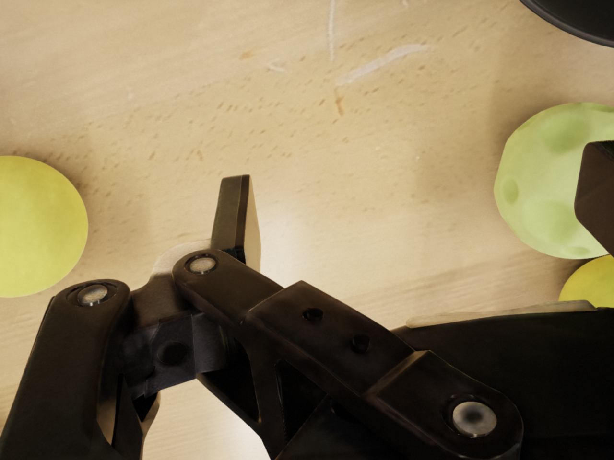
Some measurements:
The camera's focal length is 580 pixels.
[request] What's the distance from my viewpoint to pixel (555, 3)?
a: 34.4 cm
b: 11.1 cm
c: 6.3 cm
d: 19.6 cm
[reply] d
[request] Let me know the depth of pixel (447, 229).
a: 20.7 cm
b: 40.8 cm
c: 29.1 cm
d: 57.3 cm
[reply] c
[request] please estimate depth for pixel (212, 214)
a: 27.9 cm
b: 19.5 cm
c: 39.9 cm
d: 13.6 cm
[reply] a
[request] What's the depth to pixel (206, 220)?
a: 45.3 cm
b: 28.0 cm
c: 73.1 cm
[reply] b
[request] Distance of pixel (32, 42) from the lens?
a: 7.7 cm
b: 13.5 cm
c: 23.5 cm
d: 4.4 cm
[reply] c
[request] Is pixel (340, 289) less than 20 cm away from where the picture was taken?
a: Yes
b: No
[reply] b
